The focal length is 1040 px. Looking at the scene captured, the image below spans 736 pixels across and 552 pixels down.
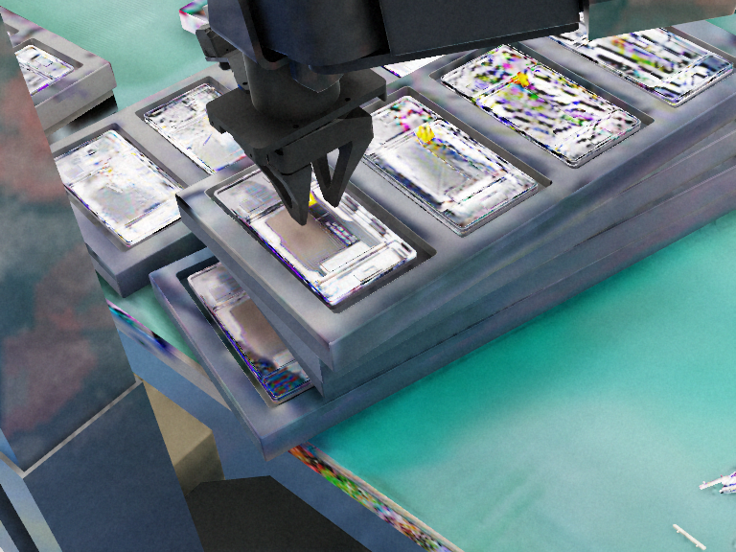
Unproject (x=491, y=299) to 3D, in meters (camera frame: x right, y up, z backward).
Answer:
(0.090, -0.017, -0.758)

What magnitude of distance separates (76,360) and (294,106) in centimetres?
22.3

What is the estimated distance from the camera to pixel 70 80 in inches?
38.77

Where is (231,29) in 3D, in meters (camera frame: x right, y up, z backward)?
(-0.079, 0.143, -0.603)

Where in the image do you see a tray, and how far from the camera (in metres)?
[200,328], 0.784 metres

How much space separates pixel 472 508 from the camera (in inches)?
27.13

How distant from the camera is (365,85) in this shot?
2.179 ft

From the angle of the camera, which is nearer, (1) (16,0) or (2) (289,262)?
(2) (289,262)

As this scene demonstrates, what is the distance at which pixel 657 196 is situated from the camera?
2.629 feet

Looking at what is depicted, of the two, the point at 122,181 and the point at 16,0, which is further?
the point at 16,0

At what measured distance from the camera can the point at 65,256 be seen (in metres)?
0.461

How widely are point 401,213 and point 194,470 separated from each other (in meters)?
0.728

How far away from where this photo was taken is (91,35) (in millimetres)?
1150

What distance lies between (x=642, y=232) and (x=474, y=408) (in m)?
0.199

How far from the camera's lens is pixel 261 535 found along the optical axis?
124.0 centimetres

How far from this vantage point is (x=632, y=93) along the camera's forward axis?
0.808 meters

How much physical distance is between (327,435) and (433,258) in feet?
0.498

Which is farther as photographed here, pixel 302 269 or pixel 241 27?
pixel 302 269
